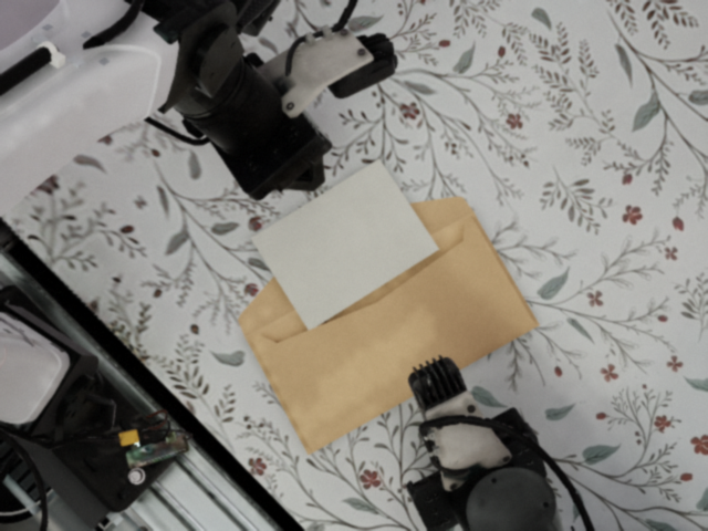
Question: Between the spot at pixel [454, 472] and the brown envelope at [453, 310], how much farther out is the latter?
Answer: Approx. 0.124 m

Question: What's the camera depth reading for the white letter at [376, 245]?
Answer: Approx. 0.829 m

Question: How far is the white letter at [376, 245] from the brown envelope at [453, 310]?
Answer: Approx. 0.084 m

